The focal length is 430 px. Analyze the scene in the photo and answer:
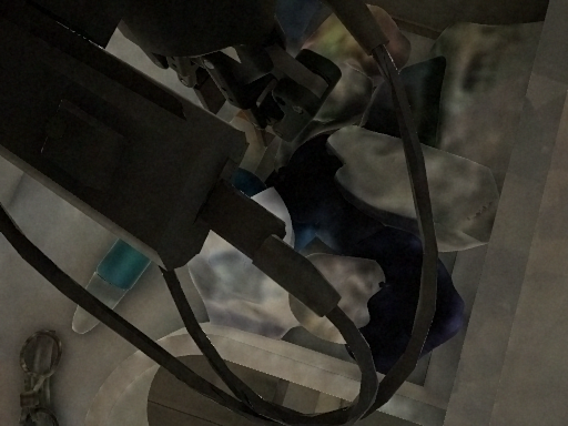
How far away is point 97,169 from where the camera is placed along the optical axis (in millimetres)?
102

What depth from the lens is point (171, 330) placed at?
29.8 centimetres

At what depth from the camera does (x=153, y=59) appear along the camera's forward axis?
0.854ft

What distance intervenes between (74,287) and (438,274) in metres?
0.202

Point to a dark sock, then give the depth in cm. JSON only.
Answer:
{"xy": [335, 220], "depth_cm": 28.4}

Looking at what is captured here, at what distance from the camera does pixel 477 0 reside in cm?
30.4

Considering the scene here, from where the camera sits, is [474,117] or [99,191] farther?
[474,117]

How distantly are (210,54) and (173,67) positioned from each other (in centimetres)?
5.0

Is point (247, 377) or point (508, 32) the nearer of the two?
point (508, 32)

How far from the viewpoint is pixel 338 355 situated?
0.979 ft

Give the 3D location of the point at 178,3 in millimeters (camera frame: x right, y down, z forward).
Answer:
(-36, -70, 143)

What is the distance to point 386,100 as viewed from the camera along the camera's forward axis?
12.06 inches

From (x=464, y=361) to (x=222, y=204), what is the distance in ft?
0.465

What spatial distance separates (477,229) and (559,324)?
5.43 inches

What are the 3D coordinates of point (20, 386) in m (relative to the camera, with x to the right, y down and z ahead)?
(-0.179, 0.118, 0.289)

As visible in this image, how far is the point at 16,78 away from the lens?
0.111m

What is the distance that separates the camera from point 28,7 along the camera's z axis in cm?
11.4

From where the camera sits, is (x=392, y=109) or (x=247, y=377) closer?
(x=392, y=109)
